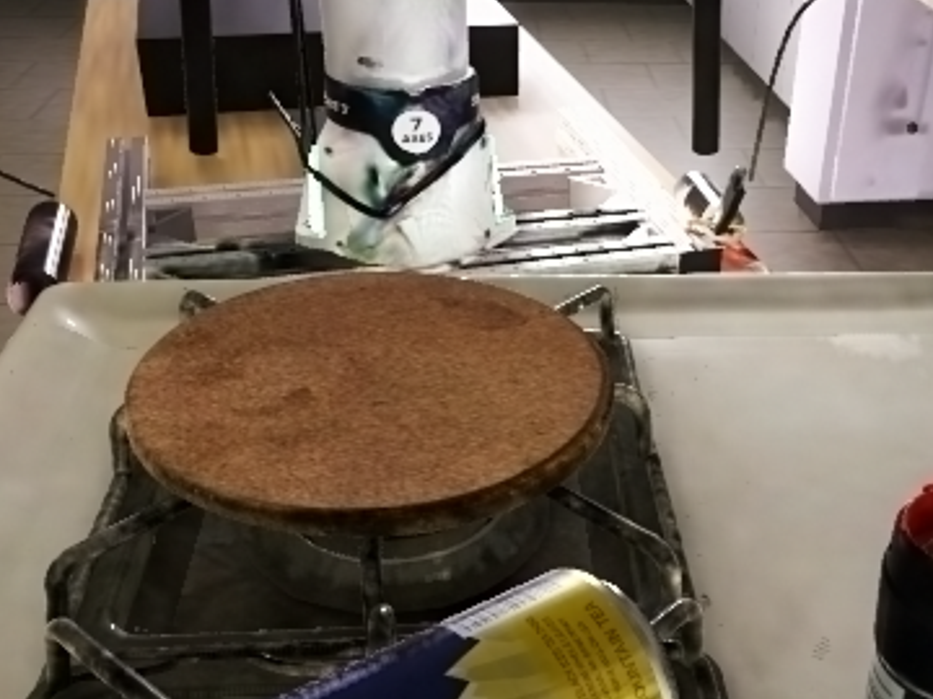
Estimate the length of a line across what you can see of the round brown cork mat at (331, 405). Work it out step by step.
Actual size ≈ 18.0 cm
Edges: (125, 405), (613, 405)
Size in the image = 613 − 125 = 488 px
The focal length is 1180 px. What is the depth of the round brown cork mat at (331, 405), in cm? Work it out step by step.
Depth = focal length × actual size ÷ size in the image = 1180 × 18.0 ÷ 488 = 43.5 cm
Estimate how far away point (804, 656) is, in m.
0.40
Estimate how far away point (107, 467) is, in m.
0.48
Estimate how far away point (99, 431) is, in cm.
50.5
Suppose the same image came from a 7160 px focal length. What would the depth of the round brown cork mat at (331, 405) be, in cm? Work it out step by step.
Depth = focal length × actual size ÷ size in the image = 7160 × 18.0 ÷ 488 = 264.1 cm
